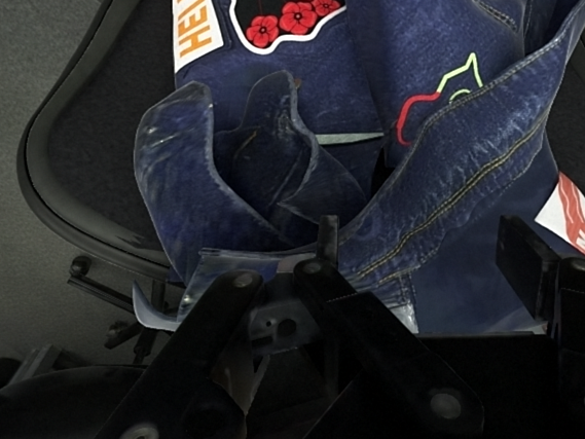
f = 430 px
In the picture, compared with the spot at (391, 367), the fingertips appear higher.
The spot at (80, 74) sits 30.9 centimetres from the gripper's fingertips.
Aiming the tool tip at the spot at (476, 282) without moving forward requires 5.2 centimetres to the right and 6.8 centimetres down.
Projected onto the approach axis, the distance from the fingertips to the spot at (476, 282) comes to 7.1 centimetres.
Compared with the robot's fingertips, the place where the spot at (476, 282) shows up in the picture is lower.
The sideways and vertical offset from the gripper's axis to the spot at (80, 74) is 23.5 centimetres to the left and 4.8 centimetres up.
